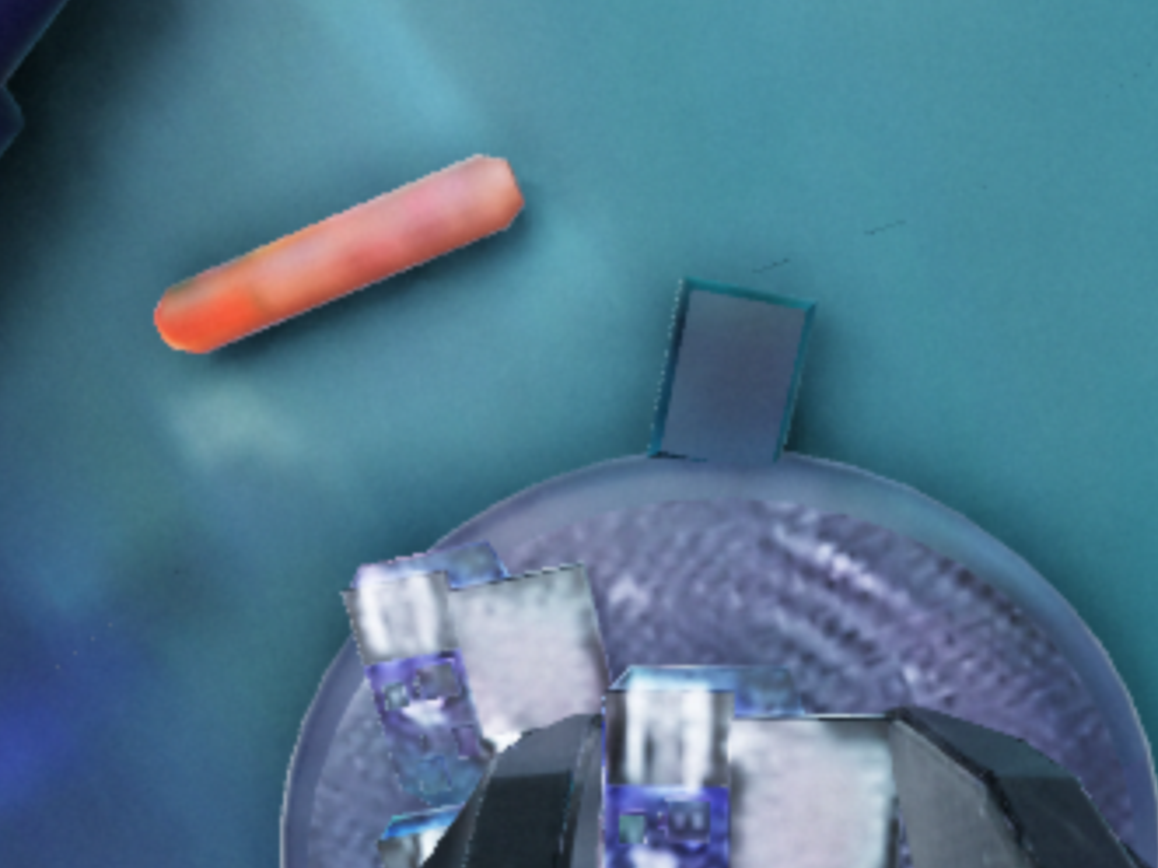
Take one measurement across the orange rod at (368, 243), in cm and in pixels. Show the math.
Actual span ~ 4.7 cm
Edge pixels: (161, 333), (517, 180)
Span in the image = sqrt((517 - 161)**2 + (333 - 180)**2) = 387 px
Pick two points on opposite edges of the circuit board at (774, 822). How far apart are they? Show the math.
Actual span ~ 3.1 cm
Edge pixels: (606, 822), (899, 822)
Span in the image = 899 - 606 = 293 px
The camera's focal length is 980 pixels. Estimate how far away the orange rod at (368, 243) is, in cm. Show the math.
Depth = focal length * actual span / span in the image = 980 * 4.7 / 387 = 11.9 cm
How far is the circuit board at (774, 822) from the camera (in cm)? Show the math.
Depth = focal length * actual span / span in the image = 980 * 3.1 / 293 = 10.4 cm
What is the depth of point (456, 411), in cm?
13.0
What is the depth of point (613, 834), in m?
0.107
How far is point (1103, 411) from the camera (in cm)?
12.7
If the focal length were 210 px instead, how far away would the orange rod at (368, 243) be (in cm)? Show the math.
Depth = focal length * actual span / span in the image = 210 * 4.7 / 387 = 2.6 cm
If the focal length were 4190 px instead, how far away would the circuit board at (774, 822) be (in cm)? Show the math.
Depth = focal length * actual span / span in the image = 4190 * 3.1 / 293 = 44.3 cm
